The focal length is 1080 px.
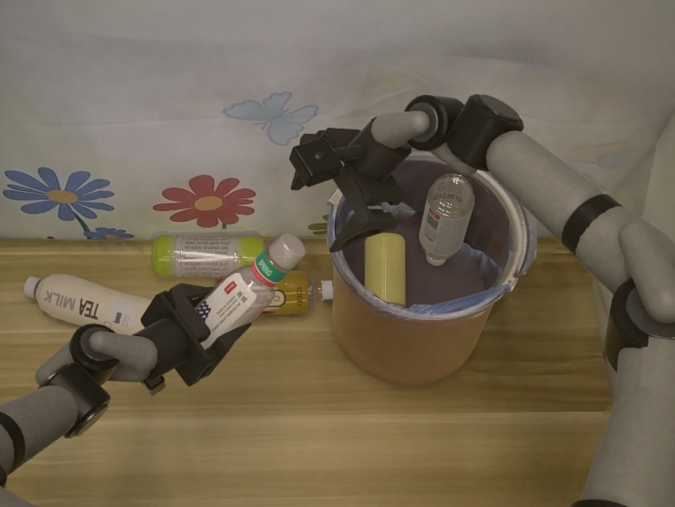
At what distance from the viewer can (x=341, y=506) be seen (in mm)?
1503

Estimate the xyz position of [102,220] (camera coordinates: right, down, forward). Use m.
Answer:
(-0.353, -0.050, 1.624)

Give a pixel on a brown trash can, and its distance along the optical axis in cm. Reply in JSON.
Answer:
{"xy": [393, 344], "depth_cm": 145.3}

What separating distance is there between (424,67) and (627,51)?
0.244m

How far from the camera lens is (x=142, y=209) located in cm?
159.9

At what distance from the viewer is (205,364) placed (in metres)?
1.230

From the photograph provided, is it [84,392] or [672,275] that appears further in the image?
[84,392]

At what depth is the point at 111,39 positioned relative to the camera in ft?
4.071

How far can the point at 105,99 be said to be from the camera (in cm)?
134.6

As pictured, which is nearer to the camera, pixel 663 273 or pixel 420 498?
pixel 663 273

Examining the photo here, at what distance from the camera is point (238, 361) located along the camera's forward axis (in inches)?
62.97

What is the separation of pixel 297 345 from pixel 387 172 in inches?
19.75

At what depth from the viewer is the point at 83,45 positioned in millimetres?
1249

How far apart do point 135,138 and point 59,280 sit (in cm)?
28.4

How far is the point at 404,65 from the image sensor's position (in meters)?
1.329

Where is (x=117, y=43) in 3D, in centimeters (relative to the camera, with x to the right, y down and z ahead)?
(-25.4, -24.2, 124.9)

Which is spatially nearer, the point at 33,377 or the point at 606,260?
the point at 606,260

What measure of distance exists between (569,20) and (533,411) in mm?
607
